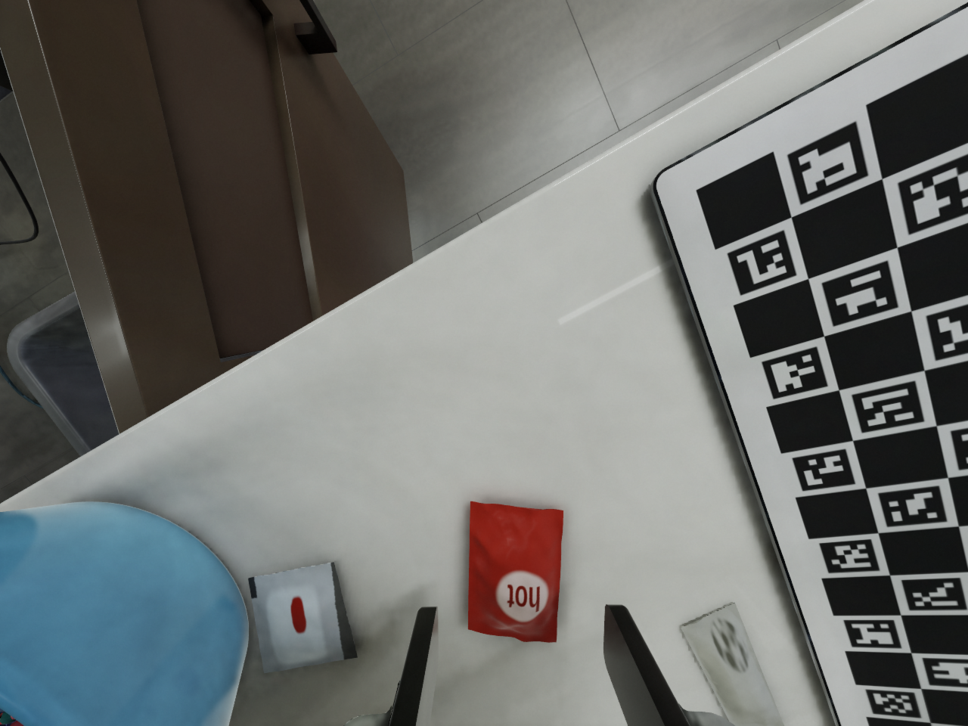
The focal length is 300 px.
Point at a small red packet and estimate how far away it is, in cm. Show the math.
Pixel: (497, 562)
Endpoints: (468, 570), (560, 574)
Apparent span = √((560 − 468)² + (574 − 570)²) = 92 px
True span ≈ 3.9 cm
Depth = focal length × true span / apparent span = 300 × 3.9 / 92 = 12.7 cm
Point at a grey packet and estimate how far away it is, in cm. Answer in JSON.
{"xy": [314, 633], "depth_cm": 13.4}
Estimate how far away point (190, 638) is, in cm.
10.2
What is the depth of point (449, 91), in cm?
85.6
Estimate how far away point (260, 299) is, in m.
0.274
